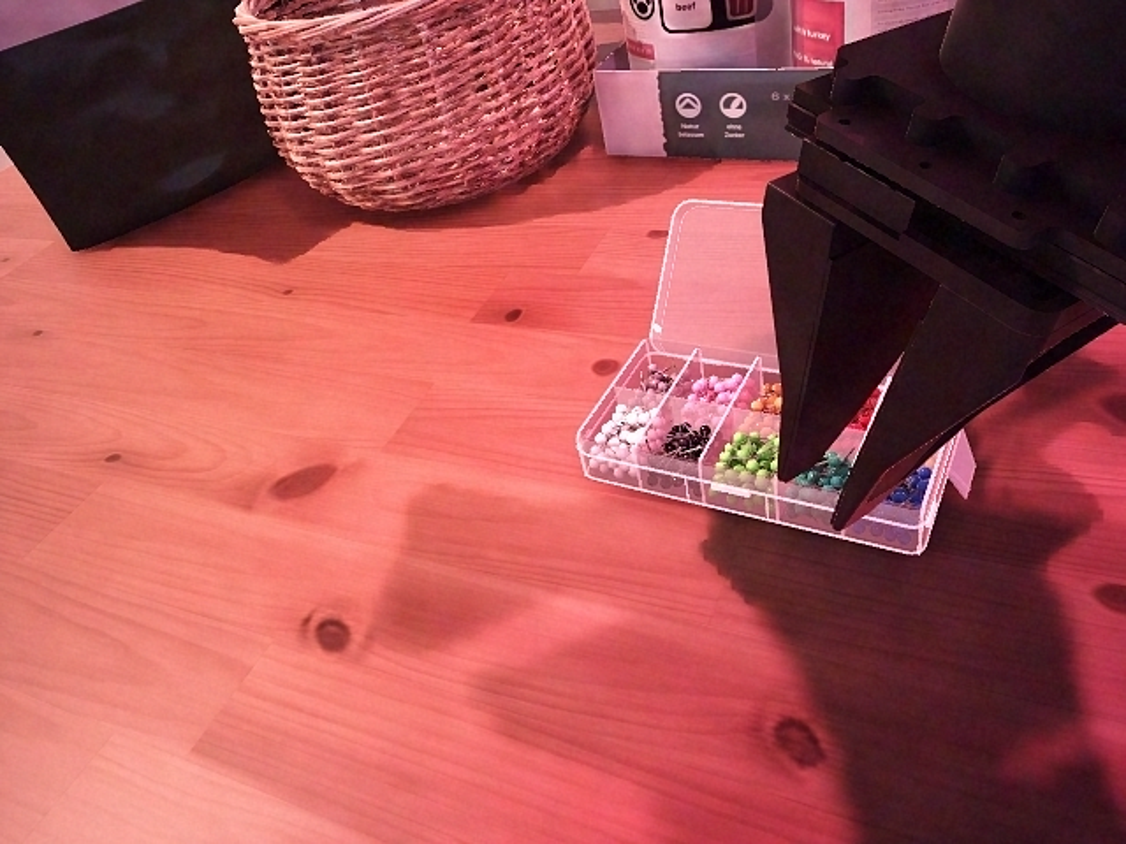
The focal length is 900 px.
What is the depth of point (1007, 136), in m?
0.16
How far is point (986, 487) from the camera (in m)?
0.30
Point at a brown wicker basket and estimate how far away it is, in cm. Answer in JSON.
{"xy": [430, 129], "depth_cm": 49.2}
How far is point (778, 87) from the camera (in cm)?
47.4
